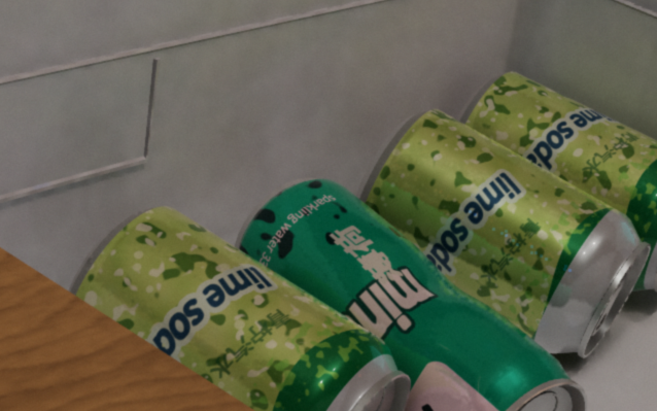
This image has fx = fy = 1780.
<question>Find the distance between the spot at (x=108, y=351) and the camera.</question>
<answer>Close to 13.2 inches.</answer>
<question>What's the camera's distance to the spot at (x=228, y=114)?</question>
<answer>Roughly 28.2 inches from the viewpoint.</answer>
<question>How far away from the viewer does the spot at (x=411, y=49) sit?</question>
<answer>Depth: 31.3 inches.</answer>
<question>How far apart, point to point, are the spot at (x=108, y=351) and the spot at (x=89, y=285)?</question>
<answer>It comes to 11.0 inches.</answer>
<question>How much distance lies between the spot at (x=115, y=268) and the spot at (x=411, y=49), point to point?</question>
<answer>9.2 inches</answer>
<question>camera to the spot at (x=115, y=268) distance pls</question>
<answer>Around 24.1 inches.</answer>
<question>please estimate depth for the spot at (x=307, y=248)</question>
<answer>Its depth is about 26.4 inches.</answer>
